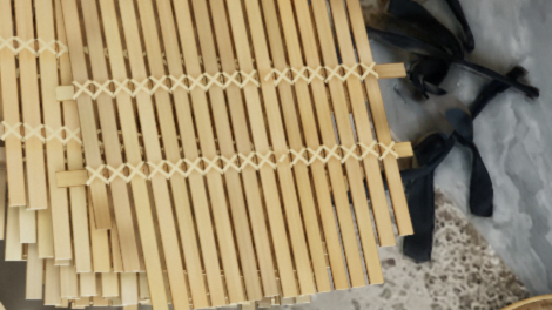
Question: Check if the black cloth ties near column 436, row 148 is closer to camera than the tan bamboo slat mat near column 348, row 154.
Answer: No

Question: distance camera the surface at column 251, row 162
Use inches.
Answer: About 31 in

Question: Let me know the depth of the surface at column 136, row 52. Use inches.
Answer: About 31 in

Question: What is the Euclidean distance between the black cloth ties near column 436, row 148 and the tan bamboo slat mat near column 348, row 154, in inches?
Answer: About 7 in

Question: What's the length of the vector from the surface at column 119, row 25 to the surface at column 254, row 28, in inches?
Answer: About 5 in

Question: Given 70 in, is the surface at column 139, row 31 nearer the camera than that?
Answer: Yes

